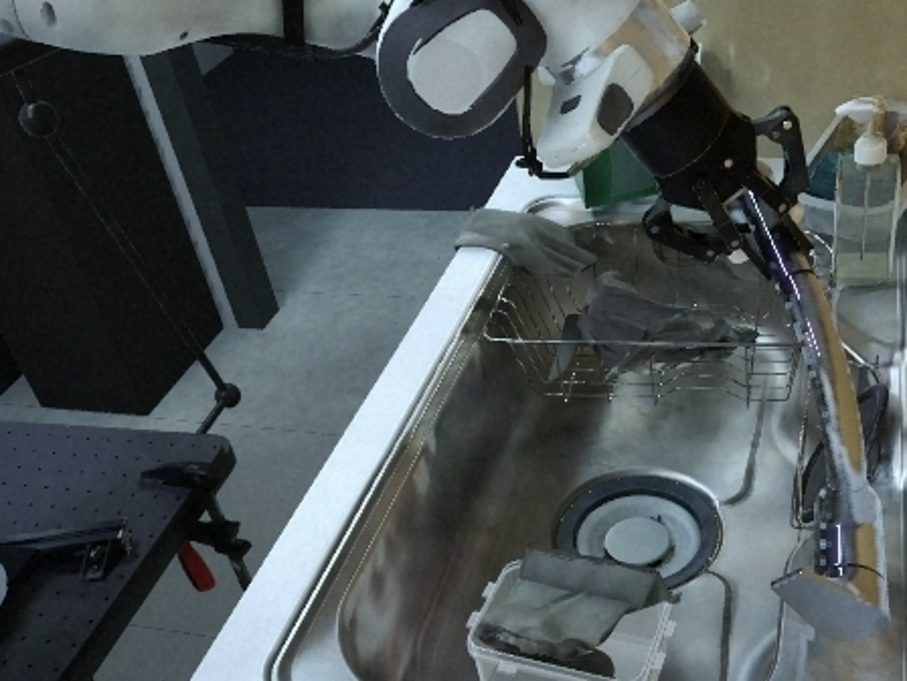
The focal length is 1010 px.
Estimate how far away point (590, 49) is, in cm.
64.9
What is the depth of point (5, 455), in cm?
126.7
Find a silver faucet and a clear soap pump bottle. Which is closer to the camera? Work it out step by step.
Silver faucet: pixel (843, 540), depth ≈ 74.0 cm
Clear soap pump bottle: pixel (855, 217), depth ≈ 110.7 cm
Depths: 74.0 < 110.7
Answer: silver faucet
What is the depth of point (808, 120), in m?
1.38
